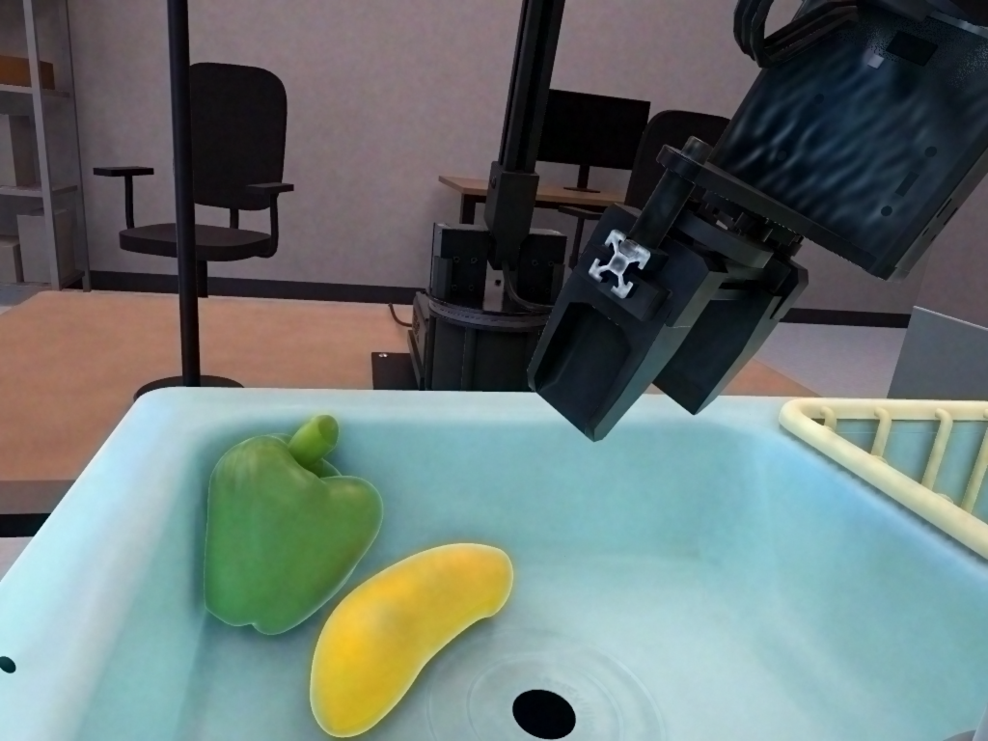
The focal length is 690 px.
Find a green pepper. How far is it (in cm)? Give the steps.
Position in the image: (302, 508)
Edge pixels: (231, 447), (324, 603)
Apparent span = sqrt((324 - 231)^2 + (603 - 447)^2) = 182 px
Physical span ≈ 5.3 cm
Depth = focal length * physical span / apparent span = 690 * 5.3 / 182 = 20.1 cm
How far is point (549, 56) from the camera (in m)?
0.414
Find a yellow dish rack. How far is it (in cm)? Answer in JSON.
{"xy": [921, 503], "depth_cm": 20.2}
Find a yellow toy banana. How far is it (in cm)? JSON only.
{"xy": [364, 651], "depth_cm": 16.8}
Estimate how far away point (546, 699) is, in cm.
22.9
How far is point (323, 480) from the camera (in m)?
0.205
